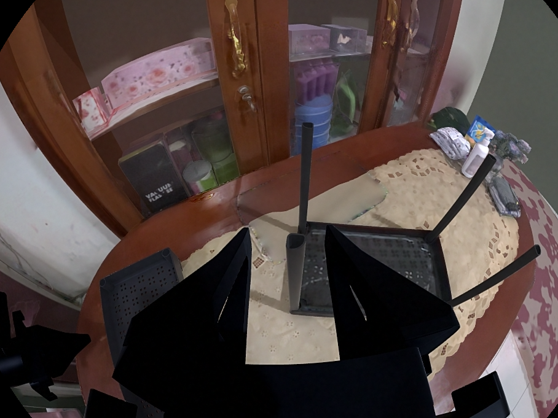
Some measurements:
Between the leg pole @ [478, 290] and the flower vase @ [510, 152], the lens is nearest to the leg pole.
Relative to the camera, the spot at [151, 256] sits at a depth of 13.5 inches.
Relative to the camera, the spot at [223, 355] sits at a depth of 2.4 inches.
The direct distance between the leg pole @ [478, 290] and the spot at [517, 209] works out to 19.2 inches.
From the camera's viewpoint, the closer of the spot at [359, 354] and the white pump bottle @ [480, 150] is the spot at [359, 354].
